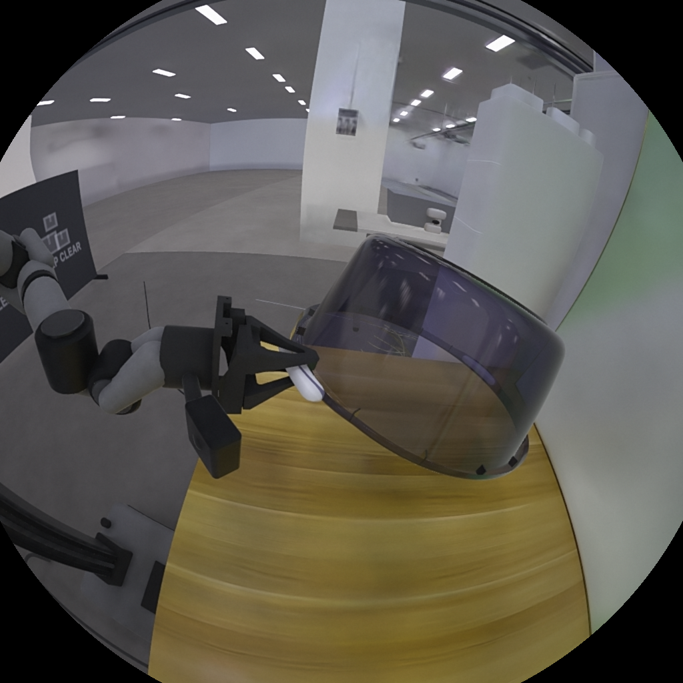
Please compute the straight-line distance between the dark translucent plastic basin @ x=391, y=377 and the spot at pixel x=304, y=374. Give it in cm. Roughly is fine. Return JSON.
Answer: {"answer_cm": 8}
Please compute the straight-line distance between the spot at pixel x=557, y=165 and the spot at pixel x=105, y=391. Give it in cm. Roughly is fine. Return JSON.
Answer: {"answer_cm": 79}
Please compute the straight-line distance between the spot at pixel x=136, y=429 and the spot at pixel x=202, y=446. Give it in cm. Roughly is fine. Return JSON.
Answer: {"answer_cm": 143}
